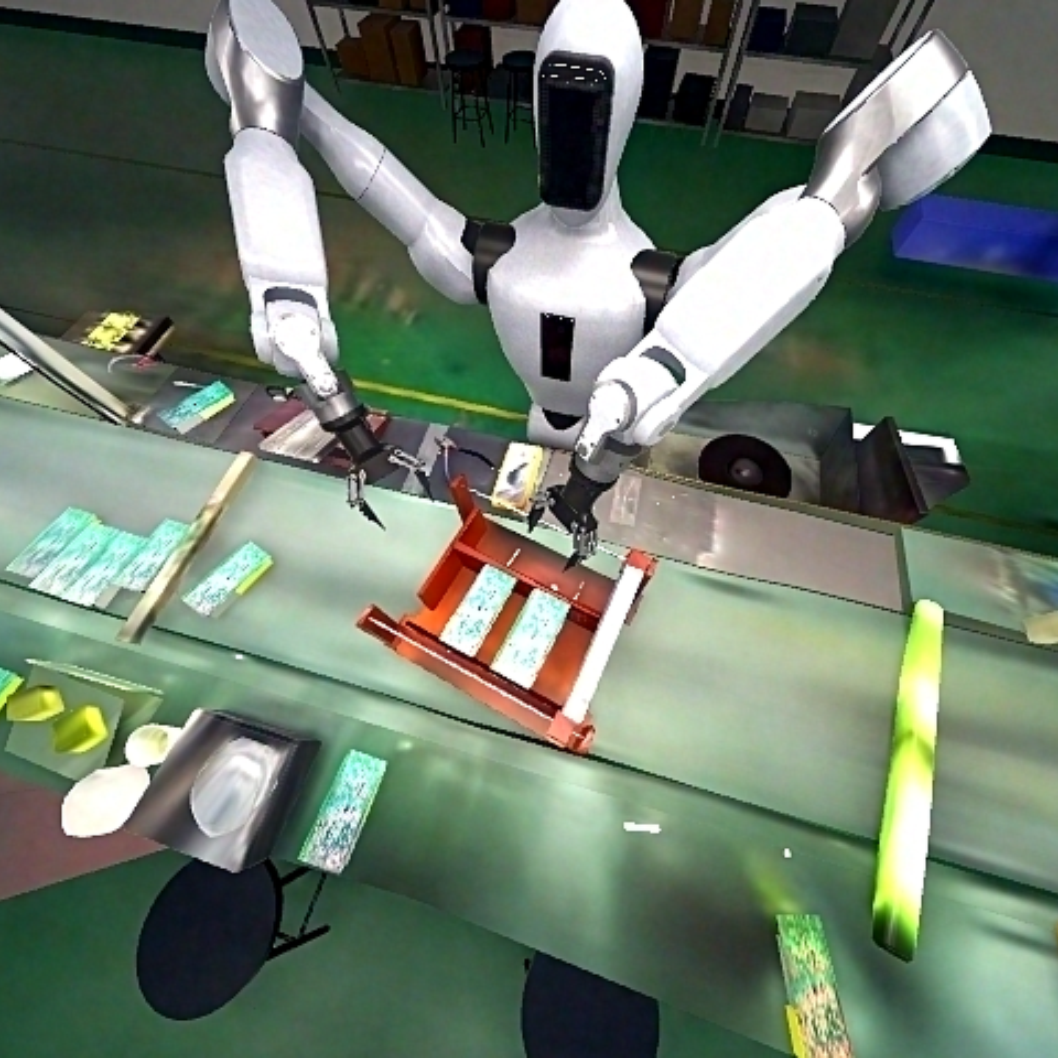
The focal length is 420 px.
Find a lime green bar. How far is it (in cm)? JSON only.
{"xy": [911, 849], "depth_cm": 66.6}
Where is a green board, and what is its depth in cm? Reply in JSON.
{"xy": [124, 543], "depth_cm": 91.6}
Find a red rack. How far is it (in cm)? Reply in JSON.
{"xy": [574, 668], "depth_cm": 81.8}
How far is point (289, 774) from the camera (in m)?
0.686
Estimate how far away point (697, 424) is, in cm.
136.6
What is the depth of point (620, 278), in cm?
68.5
